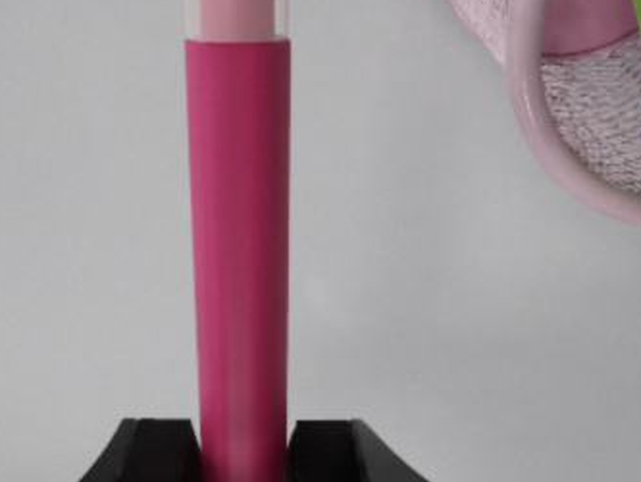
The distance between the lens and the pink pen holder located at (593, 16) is 22.8cm.
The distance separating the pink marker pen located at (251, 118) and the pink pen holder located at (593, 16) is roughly 16.4cm.
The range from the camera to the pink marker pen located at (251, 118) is 9.9cm.
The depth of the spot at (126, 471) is 11.3cm.
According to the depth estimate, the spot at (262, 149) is 10.1cm from the camera.
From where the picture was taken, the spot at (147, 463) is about 11.6cm away.
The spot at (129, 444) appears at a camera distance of 12.2cm.
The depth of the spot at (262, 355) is 11.3cm.
